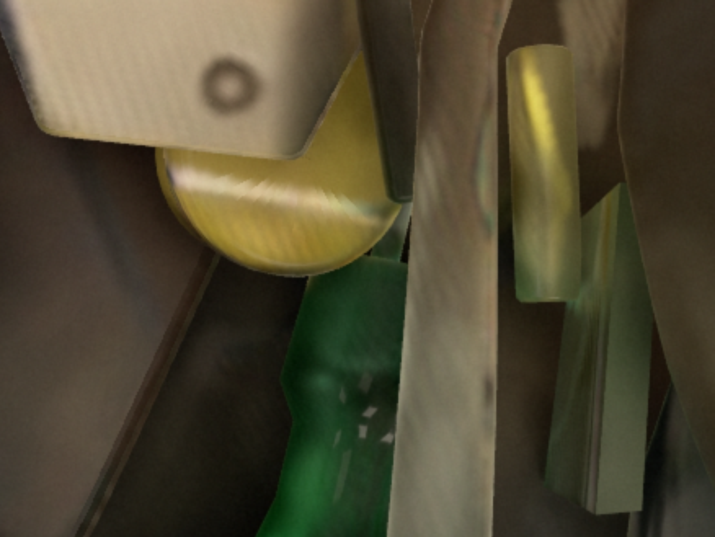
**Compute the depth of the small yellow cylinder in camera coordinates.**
Around 148 millimeters.

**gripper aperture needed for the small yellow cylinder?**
Something like 11 millimeters.

